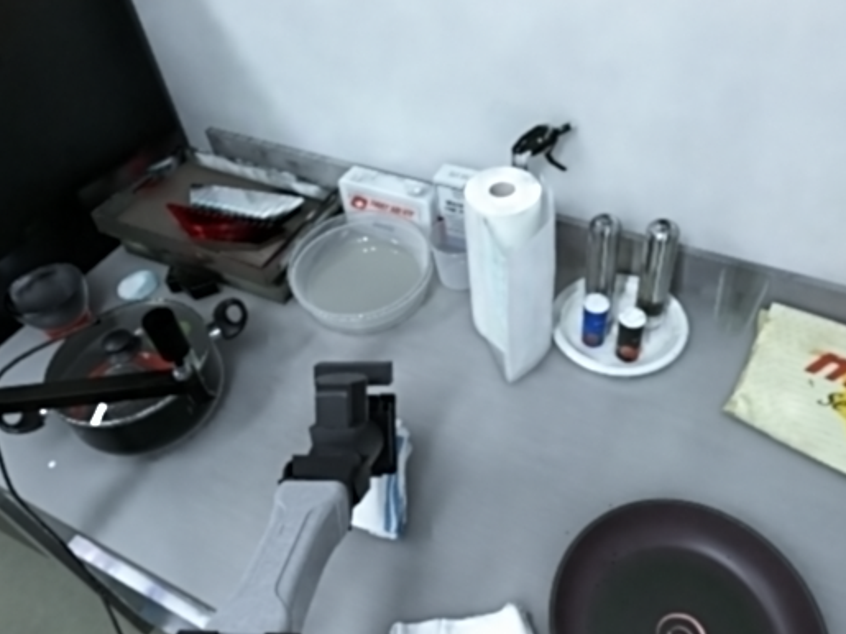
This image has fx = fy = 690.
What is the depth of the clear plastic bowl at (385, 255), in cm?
123.8
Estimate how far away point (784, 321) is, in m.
1.146
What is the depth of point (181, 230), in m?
1.364
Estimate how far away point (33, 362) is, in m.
1.228
